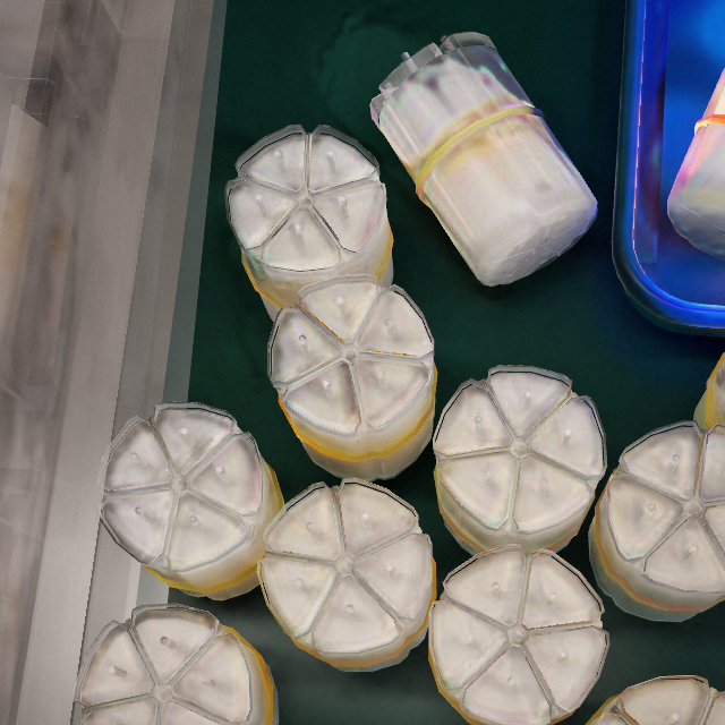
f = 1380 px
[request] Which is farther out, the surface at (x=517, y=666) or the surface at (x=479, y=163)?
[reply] The surface at (x=479, y=163).
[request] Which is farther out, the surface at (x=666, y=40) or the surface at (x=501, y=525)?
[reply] The surface at (x=666, y=40).
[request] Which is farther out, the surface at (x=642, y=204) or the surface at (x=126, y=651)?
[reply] The surface at (x=642, y=204).
